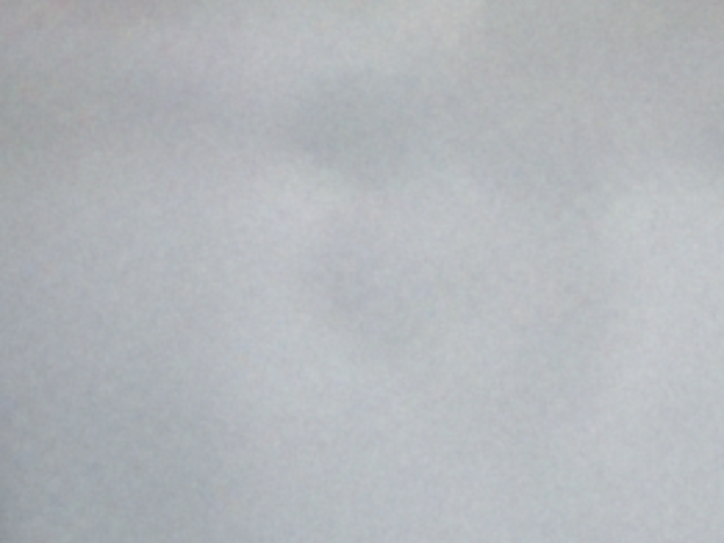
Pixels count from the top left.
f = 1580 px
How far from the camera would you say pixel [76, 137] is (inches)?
Around 4.4 inches.
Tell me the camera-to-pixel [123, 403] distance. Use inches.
Estimated at 4.4 inches.
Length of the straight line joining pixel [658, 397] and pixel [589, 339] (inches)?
About 0.3 inches apart.
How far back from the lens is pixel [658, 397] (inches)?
Maybe 4.6 inches.
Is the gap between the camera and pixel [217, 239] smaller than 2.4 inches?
no
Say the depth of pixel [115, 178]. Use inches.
4.4 inches.
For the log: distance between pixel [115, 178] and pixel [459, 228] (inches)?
I get 0.9 inches.
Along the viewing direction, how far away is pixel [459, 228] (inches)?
4.5 inches or so.
